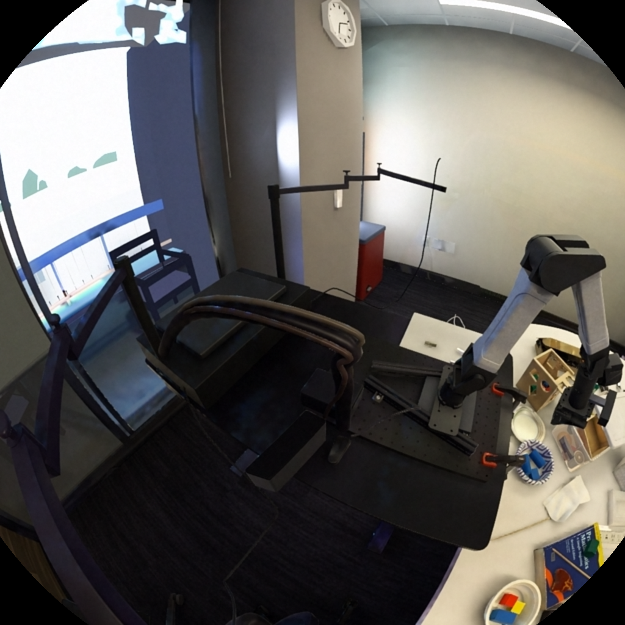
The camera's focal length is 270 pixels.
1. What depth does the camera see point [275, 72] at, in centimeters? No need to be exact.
82 cm
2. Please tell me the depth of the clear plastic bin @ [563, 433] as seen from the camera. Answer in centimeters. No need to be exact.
49 cm
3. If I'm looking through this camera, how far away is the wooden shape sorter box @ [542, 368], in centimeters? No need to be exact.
61 cm
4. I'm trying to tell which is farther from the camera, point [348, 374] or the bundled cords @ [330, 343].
point [348, 374]
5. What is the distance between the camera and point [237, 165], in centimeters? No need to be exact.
122 cm
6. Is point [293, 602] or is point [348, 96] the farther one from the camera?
point [348, 96]
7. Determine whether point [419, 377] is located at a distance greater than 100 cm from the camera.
no
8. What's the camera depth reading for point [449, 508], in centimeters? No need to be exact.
37 cm
